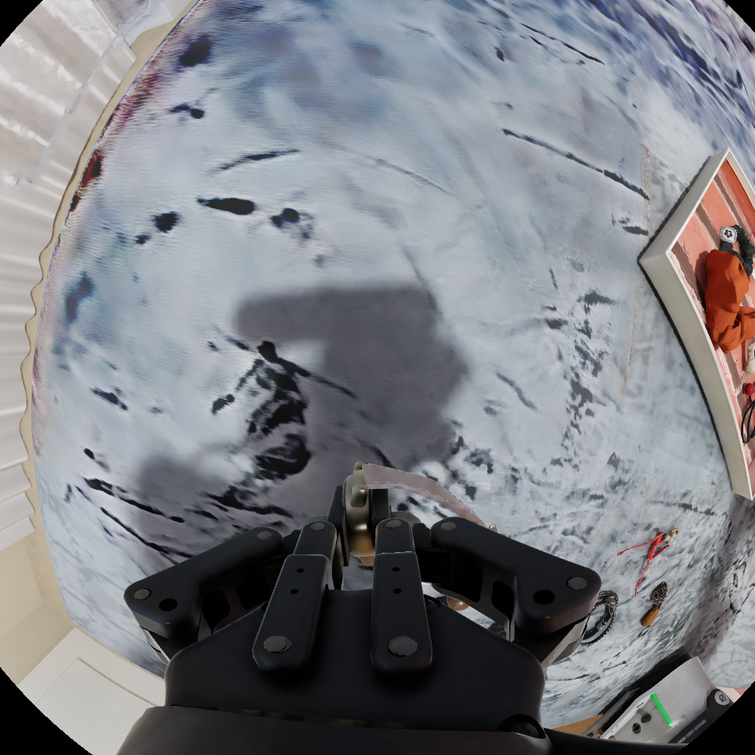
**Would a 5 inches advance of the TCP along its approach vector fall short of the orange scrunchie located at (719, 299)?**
no

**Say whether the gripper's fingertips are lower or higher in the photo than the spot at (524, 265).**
lower

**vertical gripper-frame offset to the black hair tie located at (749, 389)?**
up 1.2 inches

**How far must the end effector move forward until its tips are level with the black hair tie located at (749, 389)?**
approx. 2.3 inches

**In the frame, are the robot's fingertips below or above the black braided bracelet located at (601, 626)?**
above

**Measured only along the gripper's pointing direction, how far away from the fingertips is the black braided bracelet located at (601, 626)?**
approx. 2.3 inches

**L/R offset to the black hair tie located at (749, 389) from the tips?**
right 16.3 inches

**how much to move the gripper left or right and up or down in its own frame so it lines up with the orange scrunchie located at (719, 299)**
right 12.4 inches, up 4.7 inches

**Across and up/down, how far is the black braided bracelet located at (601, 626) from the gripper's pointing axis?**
right 9.5 inches, down 8.7 inches

